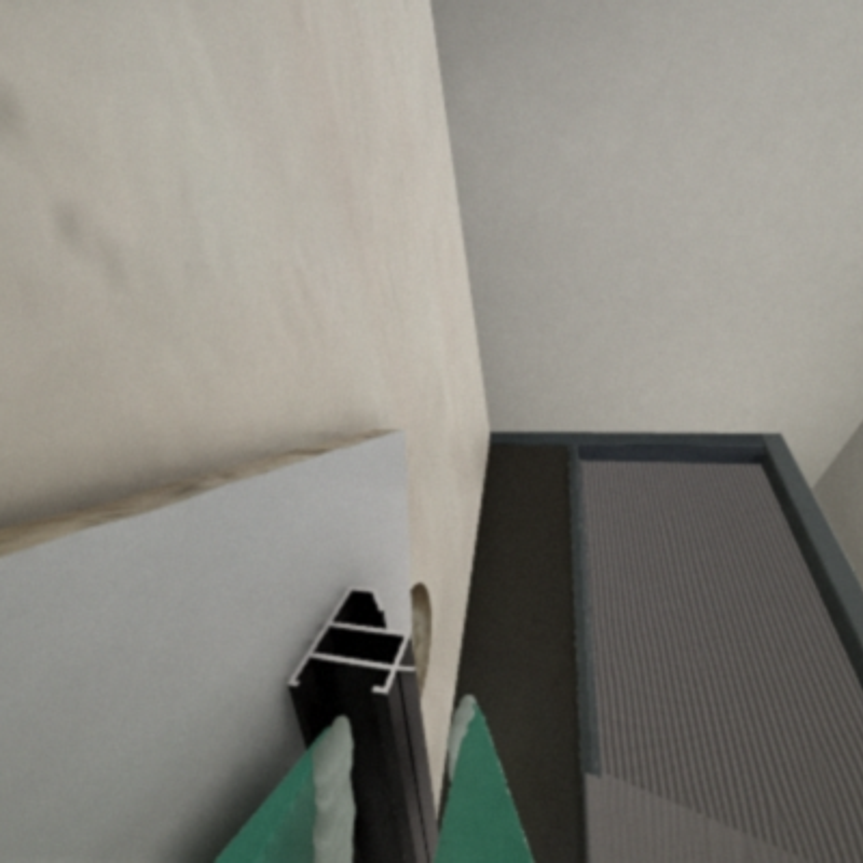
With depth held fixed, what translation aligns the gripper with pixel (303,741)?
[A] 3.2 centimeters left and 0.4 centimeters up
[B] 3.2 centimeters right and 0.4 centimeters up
A
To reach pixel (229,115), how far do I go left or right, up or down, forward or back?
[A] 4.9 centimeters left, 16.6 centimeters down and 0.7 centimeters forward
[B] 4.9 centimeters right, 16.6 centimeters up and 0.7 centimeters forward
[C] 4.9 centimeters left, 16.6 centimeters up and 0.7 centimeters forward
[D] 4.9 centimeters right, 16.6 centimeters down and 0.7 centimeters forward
C
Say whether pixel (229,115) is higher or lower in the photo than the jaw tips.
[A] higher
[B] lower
A
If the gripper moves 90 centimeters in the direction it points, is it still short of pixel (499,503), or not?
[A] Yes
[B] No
B
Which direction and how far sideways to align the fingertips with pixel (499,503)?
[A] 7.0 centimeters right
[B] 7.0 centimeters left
A
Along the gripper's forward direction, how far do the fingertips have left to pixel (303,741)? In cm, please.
0.6 centimeters
